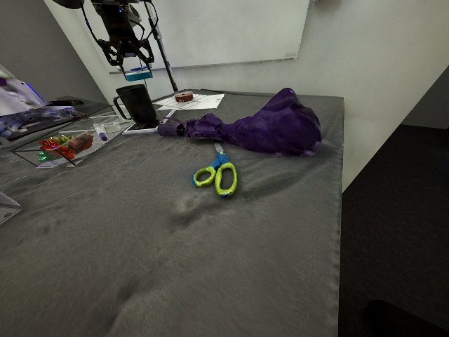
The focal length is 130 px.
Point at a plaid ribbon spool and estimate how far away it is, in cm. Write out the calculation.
Location: (181, 95)
Edge pixels: (174, 98), (192, 95)
Size in the image = √((192 − 174)² + (98 − 95)²) = 18 px
Physical size ≈ 9.2 cm
Distance from the camera = focal length × physical size / size in the image = 130 × 9.2 / 18 = 66.4 cm
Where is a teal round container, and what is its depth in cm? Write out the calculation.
Location: (145, 74)
Edge pixels: (126, 77), (150, 73)
Size in the image = √((150 − 126)² + (77 − 73)²) = 24 px
Physical size ≈ 7.6 cm
Distance from the camera = focal length × physical size / size in the image = 130 × 7.6 / 24 = 41.2 cm
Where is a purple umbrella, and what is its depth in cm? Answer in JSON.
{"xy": [285, 109], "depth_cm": 25.4}
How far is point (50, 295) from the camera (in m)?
0.143
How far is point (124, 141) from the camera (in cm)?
40.3
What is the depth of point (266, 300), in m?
0.124
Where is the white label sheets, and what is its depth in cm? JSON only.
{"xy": [169, 103], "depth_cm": 66.6}
